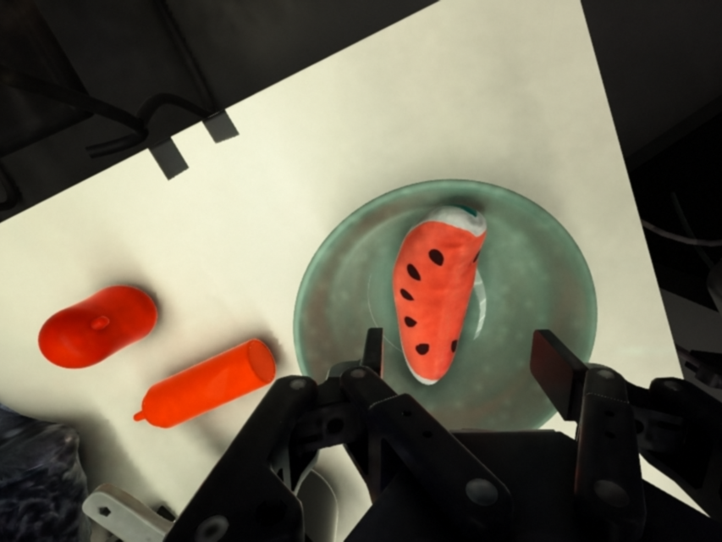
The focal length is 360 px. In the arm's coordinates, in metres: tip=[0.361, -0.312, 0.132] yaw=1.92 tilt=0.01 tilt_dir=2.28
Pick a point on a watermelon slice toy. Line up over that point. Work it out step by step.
Watermelon slice toy: pixel (431, 290)
Spot straight below the gripper: (440, 302)
Error right in the picture ~ -0.006 m
Error up in the picture ~ 0.009 m
Picture right, in the arm's axes = (cos(yaw), sin(yaw)) = (cos(1.92), sin(1.92)) = (-0.342, 0.940)
Picture up, in the arm's axes = (-sin(yaw), cos(yaw)) = (-0.940, -0.342)
Move = error right * picture right + error up * picture up = -0.006 * (-0.342, 0.940) + 0.009 * (-0.940, -0.342) = (-0.006, -0.009) m
New position = tip + move = (0.361, -0.312) + (-0.006, -0.009) = (0.355, -0.321) m
Distance to move = sqrt((-0.006)**2 + (-0.009)**2) = 0.011 m
Lined up already (within 0.02 m)? 0.011 < 0.02, so yes
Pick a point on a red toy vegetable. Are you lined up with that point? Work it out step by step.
Red toy vegetable: pixel (106, 331)
Spot straight below the gripper: (440, 302)
Error right in the picture ~ -0.213 m
Error up in the picture ~ -0.026 m
Picture right, in the arm's axes = (cos(yaw), sin(yaw)) = (cos(1.92), sin(1.92)) = (-0.342, 0.940)
Picture up, in the arm's axes = (-sin(yaw), cos(yaw)) = (-0.940, -0.342)
Move = error right * picture right + error up * picture up = -0.213 * (-0.342, 0.940) + (-0.026) * (-0.940, -0.342) = (0.097, -0.191) m
New position = tip + move = (0.361, -0.312) + (0.097, -0.191) = (0.458, -0.503) m
Distance to move = sqrt(0.097**2 + (-0.191)**2) = 0.214 m
Lined up (within 0.02 m)? 0.214 >= 0.02, so no
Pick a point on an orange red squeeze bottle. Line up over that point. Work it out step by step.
Orange red squeeze bottle: pixel (238, 370)
Spot straight below the gripper: (440, 302)
Error right in the picture ~ -0.139 m
Error up in the picture ~ -0.062 m
Picture right, in the arm's axes = (cos(yaw), sin(yaw)) = (cos(1.92), sin(1.92)) = (-0.342, 0.940)
Picture up, in the arm's axes = (-sin(yaw), cos(yaw)) = (-0.940, -0.342)
Move = error right * picture right + error up * picture up = -0.139 * (-0.342, 0.940) + (-0.062) * (-0.940, -0.342) = (0.106, -0.109) m
New position = tip + move = (0.361, -0.312) + (0.106, -0.109) = (0.467, -0.421) m
Distance to move = sqrt(0.106**2 + (-0.109)**2) = 0.152 m
Lined up already (within 0.02 m)? 0.152 >= 0.02, so no
